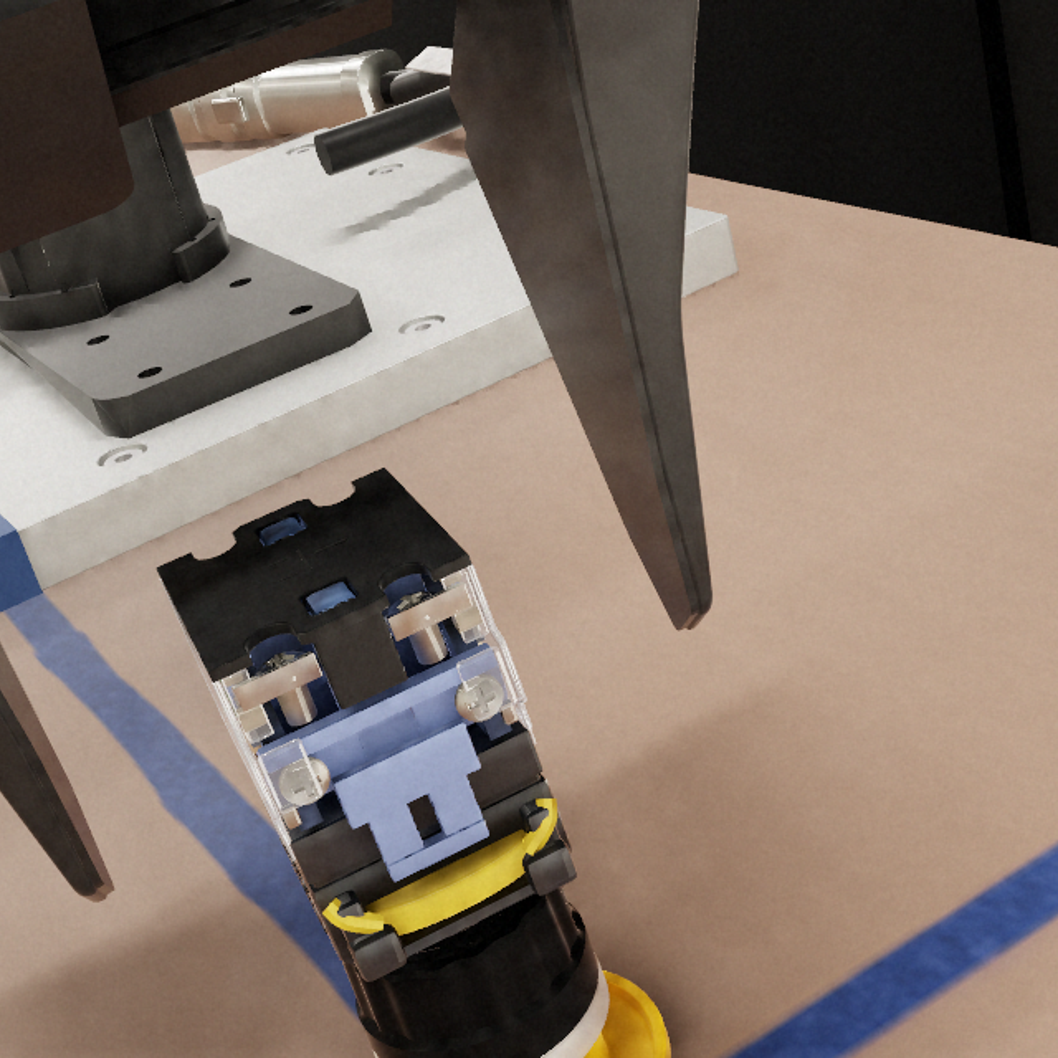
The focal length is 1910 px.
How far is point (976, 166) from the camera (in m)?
1.149
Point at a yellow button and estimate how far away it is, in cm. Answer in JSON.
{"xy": [395, 701], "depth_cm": 19.3}
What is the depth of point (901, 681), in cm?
30.3
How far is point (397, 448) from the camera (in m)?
0.439
